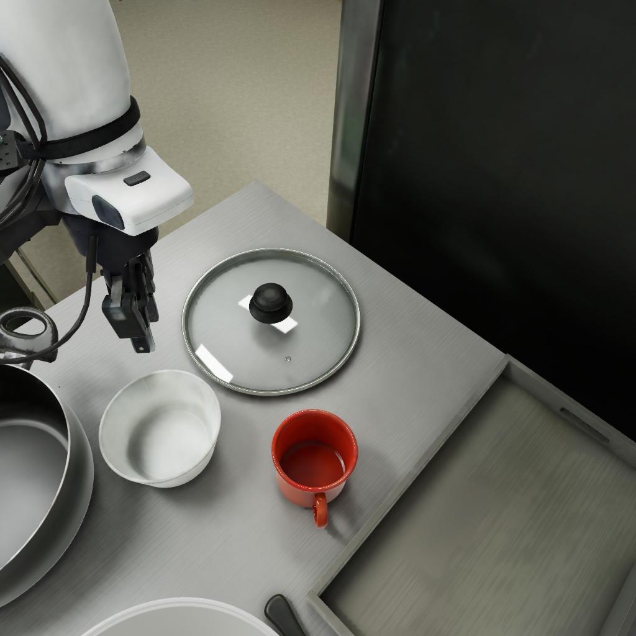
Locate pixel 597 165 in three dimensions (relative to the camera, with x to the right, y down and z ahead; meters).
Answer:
(0.300, -0.163, 0.540)

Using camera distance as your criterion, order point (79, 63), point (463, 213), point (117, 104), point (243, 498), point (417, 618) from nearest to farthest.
point (79, 63) < point (117, 104) < point (417, 618) < point (243, 498) < point (463, 213)

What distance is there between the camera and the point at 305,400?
0.643 metres

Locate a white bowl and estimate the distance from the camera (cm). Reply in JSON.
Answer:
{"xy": [179, 445], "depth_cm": 59.6}

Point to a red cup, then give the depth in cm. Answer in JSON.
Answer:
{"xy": [315, 460], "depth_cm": 59.5}

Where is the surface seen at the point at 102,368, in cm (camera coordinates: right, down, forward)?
(-28.2, 6.6, 65.8)

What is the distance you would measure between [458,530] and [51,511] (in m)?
0.412

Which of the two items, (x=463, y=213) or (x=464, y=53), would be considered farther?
(x=463, y=213)

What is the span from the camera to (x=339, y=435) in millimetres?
564

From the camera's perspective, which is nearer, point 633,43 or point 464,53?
point 633,43

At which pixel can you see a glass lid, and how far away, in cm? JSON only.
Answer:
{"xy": [280, 333], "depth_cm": 66.5}

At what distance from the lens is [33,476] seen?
0.574m

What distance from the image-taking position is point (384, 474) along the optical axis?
592 millimetres

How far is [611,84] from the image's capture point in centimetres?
48.6

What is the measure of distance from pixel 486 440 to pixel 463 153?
367 mm

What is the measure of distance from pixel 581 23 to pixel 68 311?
69.6 cm

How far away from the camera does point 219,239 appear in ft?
2.617

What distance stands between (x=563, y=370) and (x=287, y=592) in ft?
1.649

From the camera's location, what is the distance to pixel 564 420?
24.95 inches

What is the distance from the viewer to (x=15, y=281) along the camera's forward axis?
3.364 ft
